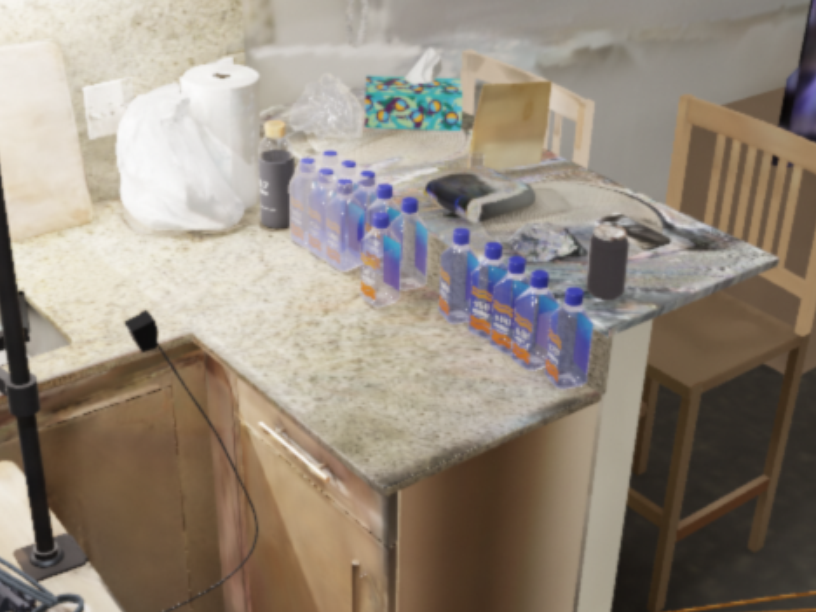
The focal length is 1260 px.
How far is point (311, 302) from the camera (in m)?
2.404
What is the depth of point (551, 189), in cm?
260.7
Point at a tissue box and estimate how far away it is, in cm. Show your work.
Location: (400, 96)
Edge pixels: (366, 88), (462, 88)
Span in the image = 462 − 366 = 96 px
Real span ≈ 21.8 cm
Depth = focal length × real span ÷ span in the image = 1260 × 21.8 ÷ 96 = 286.1 cm
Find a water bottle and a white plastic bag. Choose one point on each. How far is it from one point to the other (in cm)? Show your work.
Water bottle: pixel (379, 278), depth ≈ 235.6 cm
White plastic bag: pixel (192, 183), depth ≈ 254.0 cm
Offset across the image ≈ 44.2 cm
Depth offset = 254.0 − 235.6 = 18.4 cm
Total distance = √(offset across the image² + depth offset²) = √(44.2² + 18.4²) = 47.9 cm
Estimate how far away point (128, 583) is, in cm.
248.7
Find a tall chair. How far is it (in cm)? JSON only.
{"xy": [680, 353], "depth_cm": 274.6}
